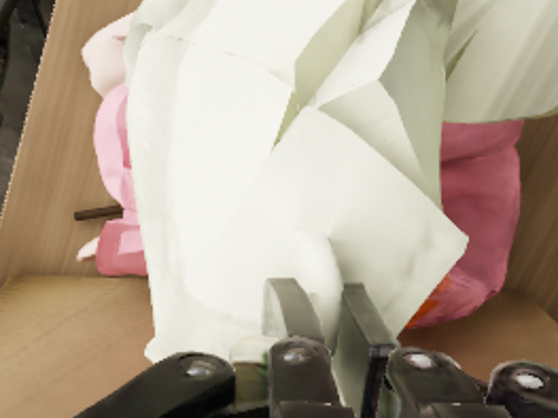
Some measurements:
[request] Check which of the spot at pixel (510,410) and the spot at pixel (295,43) is farther from the camera.
[reply] The spot at pixel (295,43)
[request] How far off is the pale crumpled shirt at pixel (304,22) from whoever took this picture?
[reply] 17.8 centimeters
[request] whether the spot at pixel (81,380) is farther from the viewer than the spot at pixel (312,312)
[reply] Yes
